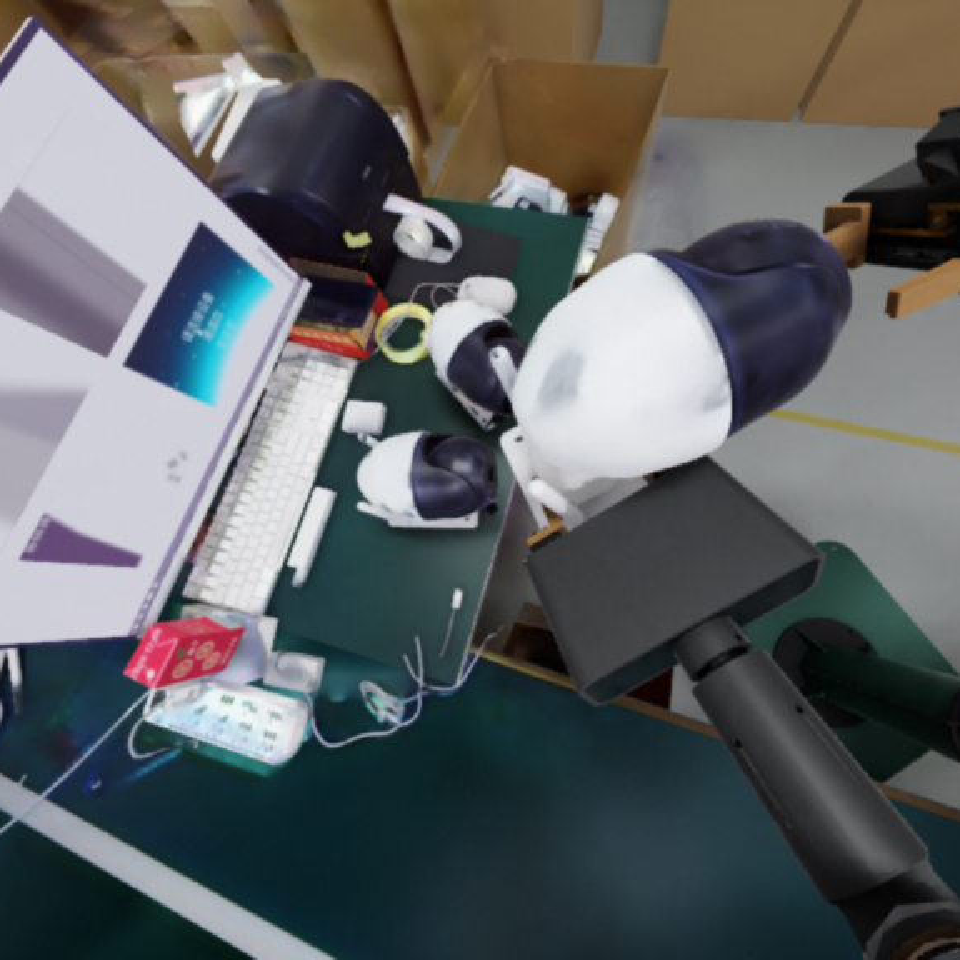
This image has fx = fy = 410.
### Give me a length estimate for the white keyboard. Roughly is fine.
18 in

### What distance separates the large cardboard box at (604, 115) from the computer monitor at (0, 502)? Roughly is fine.
55 in

### Is the breadth of the white keyboard smaller than 3 in? (Y/N)
N

